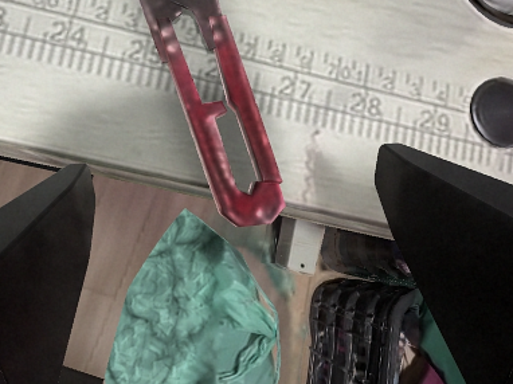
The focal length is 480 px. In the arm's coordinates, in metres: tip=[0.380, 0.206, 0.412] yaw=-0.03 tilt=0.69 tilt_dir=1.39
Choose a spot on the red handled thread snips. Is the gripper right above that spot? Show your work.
Red handled thread snips: pixel (157, 0)
Spot straight below the gripper: (164, 236)
Offset right in the image ≈ -0.014 m
Offset up in the image ≈ 0.064 m
Image right, in the arm's axes = (cos(yaw), sin(yaw)) = (cos(-0.03), sin(-0.03)) = (1.000, -0.030)
Image up, in the arm's axes = (-sin(yaw), cos(yaw)) = (0.030, 1.000)
Move = offset right × image right + offset up × image up = -0.014 × (1.000, -0.030) + 0.064 × (0.030, 1.000) = (-0.012, 0.064) m
Target = tip + move = (0.380, 0.206) + (-0.012, 0.064) = (0.368, 0.270) m
Distance to move = √((-0.012)² + 0.064²) = 0.065 m
Lined up (within 0.02 m)? 0.065 ≥ 0.02, so no
